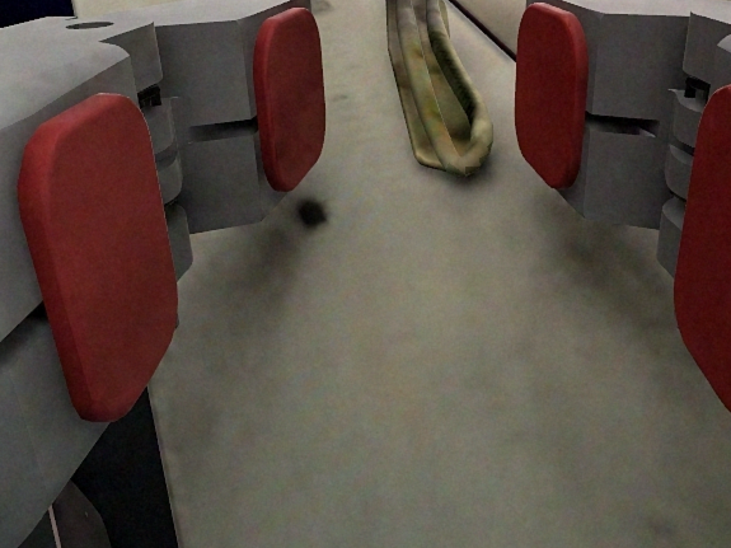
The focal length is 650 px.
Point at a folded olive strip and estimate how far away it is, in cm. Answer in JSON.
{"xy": [450, 140], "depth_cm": 15.7}
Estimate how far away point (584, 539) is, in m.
0.098
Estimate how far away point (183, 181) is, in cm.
10.4
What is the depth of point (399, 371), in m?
0.119
